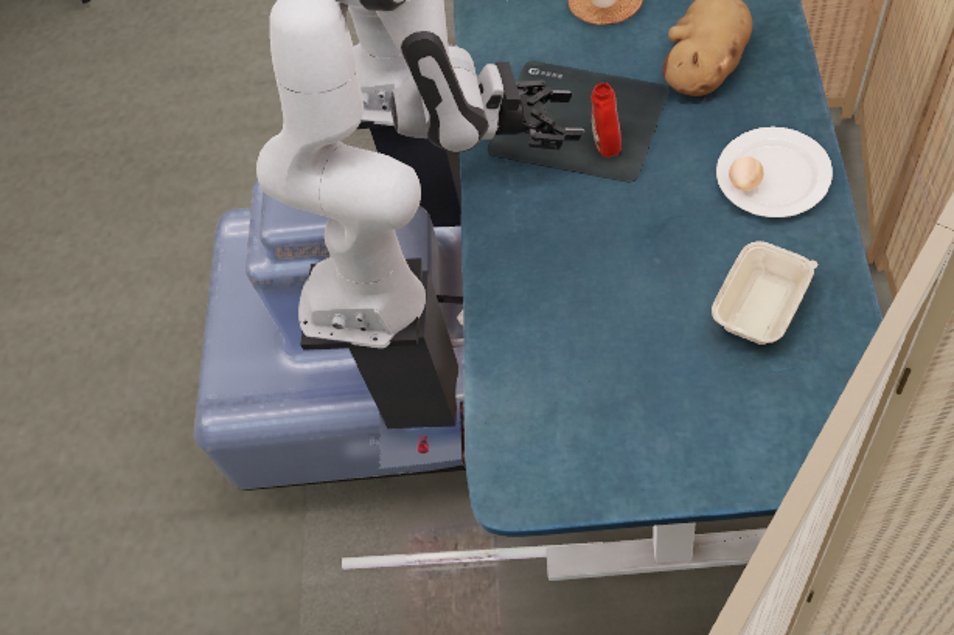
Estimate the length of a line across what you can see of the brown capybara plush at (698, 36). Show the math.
Real size ≈ 14.8 cm
Opposite edges: (679, 19), (734, 68)
Apparent size = sqrt((734 - 679)^2 + (68 - 19)^2) = 74 px
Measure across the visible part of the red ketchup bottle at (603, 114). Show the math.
Real size ≈ 14.0 cm
Opposite edges: (599, 84), (610, 156)
Apparent size = sqrt((610 - 599)^2 + (156 - 84)^2) = 73 px
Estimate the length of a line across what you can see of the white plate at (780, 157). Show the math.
Real size ≈ 20.7 cm
Opposite edges: (716, 172), (832, 172)
Apparent size = 832 - 716 = 116 px
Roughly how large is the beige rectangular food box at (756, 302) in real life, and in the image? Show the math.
Real size ≈ 17.3 cm
Opposite edges: (740, 336), (784, 248)
Apparent size = sqrt((784 - 740)^2 + (336 - 248)^2) = 98 px
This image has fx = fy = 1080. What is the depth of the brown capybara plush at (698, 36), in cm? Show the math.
Depth = focal length * real size / apparent size = 1080 * 14.8 / 74 = 216.0 cm
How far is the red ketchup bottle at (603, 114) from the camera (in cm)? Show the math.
Depth = focal length * real size / apparent size = 1080 * 14.0 / 73 = 207.1 cm
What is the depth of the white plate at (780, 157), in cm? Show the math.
Depth = focal length * real size / apparent size = 1080 * 20.7 / 116 = 192.7 cm
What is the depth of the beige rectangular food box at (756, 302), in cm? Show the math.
Depth = focal length * real size / apparent size = 1080 * 17.3 / 98 = 190.7 cm
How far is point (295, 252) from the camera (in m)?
2.004
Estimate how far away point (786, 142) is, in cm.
198.2
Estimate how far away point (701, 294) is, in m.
1.856
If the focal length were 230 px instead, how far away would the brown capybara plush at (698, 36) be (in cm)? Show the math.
Depth = focal length * real size / apparent size = 230 * 14.8 / 74 = 46.0 cm
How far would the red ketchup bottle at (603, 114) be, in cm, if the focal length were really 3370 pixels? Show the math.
Depth = focal length * real size / apparent size = 3370 * 14.0 / 73 = 646.3 cm
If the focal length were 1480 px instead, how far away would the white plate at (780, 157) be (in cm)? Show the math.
Depth = focal length * real size / apparent size = 1480 * 20.7 / 116 = 264.1 cm
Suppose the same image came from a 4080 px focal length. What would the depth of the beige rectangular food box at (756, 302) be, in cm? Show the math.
Depth = focal length * real size / apparent size = 4080 * 17.3 / 98 = 720.2 cm
